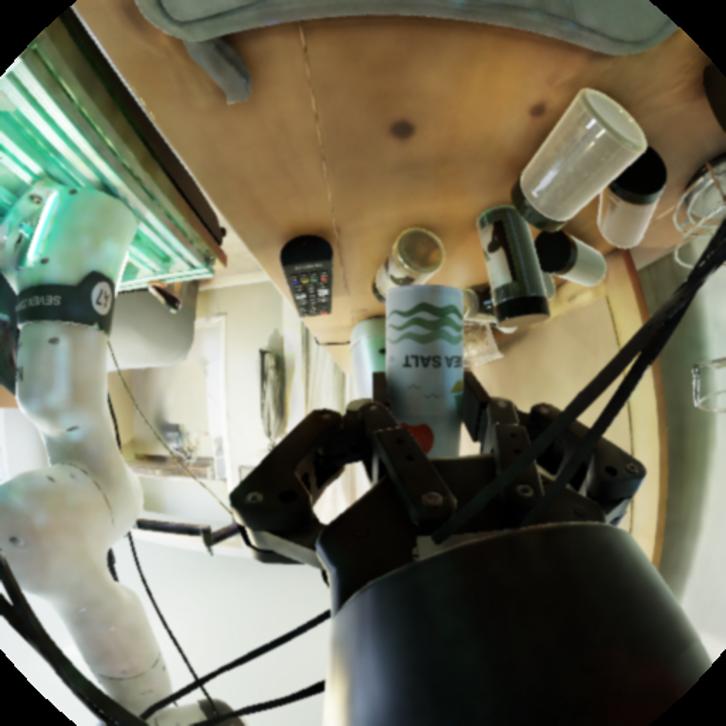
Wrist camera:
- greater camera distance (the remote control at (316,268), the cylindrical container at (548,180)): The remote control.
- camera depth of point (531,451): 6.4 centimeters.
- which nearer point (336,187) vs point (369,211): Point (336,187).
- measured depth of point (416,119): 13.0 centimeters.
